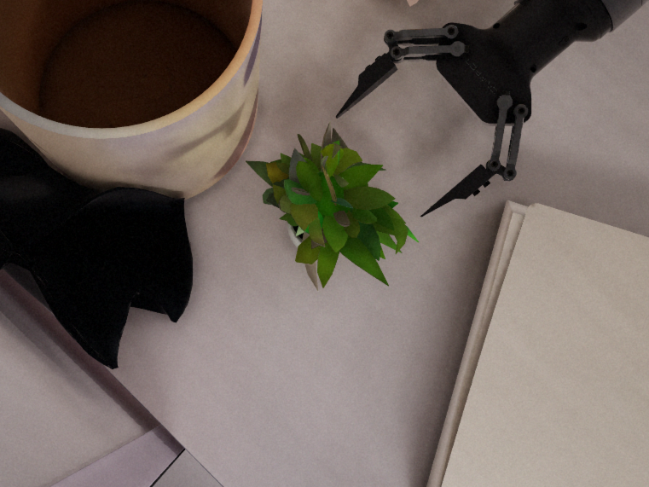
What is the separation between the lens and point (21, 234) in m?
0.528

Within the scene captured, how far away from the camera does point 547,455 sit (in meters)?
0.544

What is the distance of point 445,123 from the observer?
654 mm

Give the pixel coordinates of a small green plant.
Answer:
[321, 191]

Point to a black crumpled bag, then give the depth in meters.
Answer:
[114, 241], 0.566 meters

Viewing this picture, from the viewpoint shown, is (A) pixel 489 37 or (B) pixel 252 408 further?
(B) pixel 252 408

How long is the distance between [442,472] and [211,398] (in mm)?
183

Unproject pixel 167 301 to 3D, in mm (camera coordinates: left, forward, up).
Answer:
(116, 573, -43)

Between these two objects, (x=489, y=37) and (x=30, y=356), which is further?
(x=489, y=37)

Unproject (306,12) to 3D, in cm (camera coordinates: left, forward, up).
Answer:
(1.5, 65.9, 19.6)

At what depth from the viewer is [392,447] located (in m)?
0.606

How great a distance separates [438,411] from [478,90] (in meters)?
0.249

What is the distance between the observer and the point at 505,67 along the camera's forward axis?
1.857ft

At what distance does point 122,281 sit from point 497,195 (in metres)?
0.310

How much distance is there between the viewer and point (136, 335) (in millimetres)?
602

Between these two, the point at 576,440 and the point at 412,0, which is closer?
the point at 576,440

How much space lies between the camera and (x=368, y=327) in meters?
0.620

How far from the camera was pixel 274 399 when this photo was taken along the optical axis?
0.604 m

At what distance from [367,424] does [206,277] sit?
17.1cm
